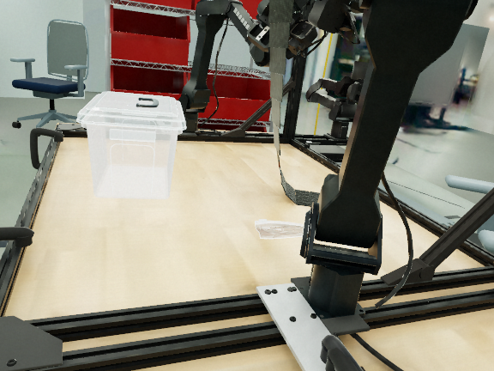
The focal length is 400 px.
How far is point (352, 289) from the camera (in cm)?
46.5
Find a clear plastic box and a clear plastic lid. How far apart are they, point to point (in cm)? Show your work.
Clear plastic box: at (119, 164), depth ≈ 75.0 cm
Clear plastic lid: at (130, 110), depth ≈ 72.6 cm
Gap in the image plane ≈ 10.1 cm
Depth gap = 75.0 - 72.6 = 2.4 cm
Straight-line distance = sqrt(gap in the image plane^2 + depth gap^2) = sqrt(10.1^2 + 2.4^2) = 10.4 cm
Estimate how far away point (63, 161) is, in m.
0.96
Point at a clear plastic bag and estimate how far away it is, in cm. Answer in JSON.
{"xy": [288, 230], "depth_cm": 63.7}
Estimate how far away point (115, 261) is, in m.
0.57
